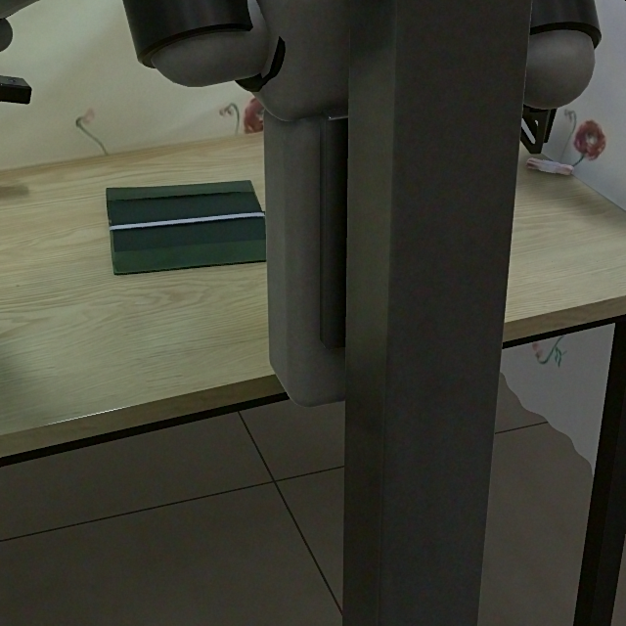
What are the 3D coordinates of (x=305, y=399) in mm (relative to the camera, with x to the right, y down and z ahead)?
(-7, 79, 1153)

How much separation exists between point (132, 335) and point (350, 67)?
48.6 cm

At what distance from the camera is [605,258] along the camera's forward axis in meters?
1.476

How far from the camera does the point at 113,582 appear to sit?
81.62 inches

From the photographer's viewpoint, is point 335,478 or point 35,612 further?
point 335,478

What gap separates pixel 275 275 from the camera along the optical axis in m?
1.132

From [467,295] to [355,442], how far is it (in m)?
0.196

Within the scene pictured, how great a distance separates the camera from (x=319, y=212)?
105.7 centimetres

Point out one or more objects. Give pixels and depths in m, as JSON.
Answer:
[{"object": "dark green cover", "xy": [148, 227], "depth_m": 1.544}]

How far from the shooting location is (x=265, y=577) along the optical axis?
2.082 meters

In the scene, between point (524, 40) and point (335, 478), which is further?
point (335, 478)

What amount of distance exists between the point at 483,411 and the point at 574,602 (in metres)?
1.095

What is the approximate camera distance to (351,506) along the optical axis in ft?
3.770

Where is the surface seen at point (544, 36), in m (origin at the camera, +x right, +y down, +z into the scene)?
(0.188, -0.225, 1.023)

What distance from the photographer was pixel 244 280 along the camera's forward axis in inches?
56.44

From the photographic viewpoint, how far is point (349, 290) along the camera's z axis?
3.434 ft

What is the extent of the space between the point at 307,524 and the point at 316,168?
49.61 inches

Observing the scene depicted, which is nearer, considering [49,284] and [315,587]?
[49,284]
